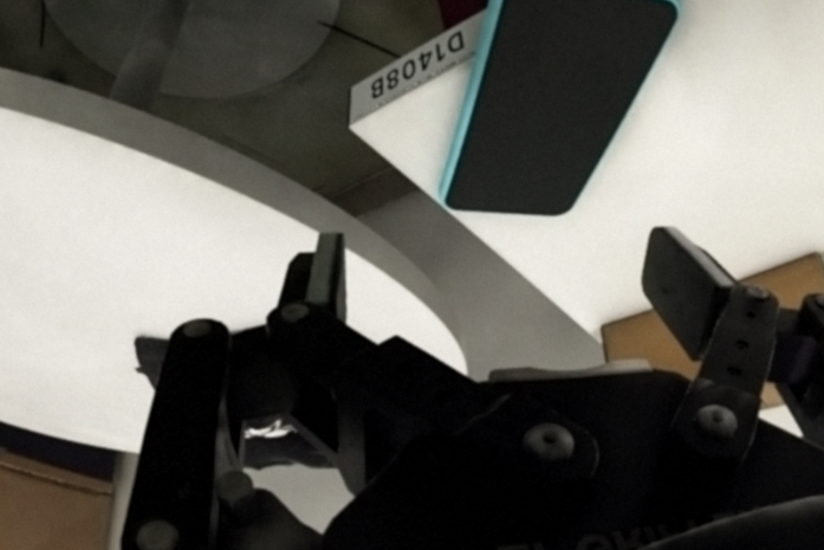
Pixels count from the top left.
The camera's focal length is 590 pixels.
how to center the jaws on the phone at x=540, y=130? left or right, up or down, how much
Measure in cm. right 3.5 cm and up 1.3 cm
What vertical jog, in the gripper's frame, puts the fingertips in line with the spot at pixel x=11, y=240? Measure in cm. down 7.3 cm
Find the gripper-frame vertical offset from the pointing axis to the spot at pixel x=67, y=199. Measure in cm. down 3.5 cm
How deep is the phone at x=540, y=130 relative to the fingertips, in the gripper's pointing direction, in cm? about 8.0 cm
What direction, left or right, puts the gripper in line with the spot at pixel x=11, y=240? left
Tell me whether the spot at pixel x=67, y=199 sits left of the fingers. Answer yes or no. yes
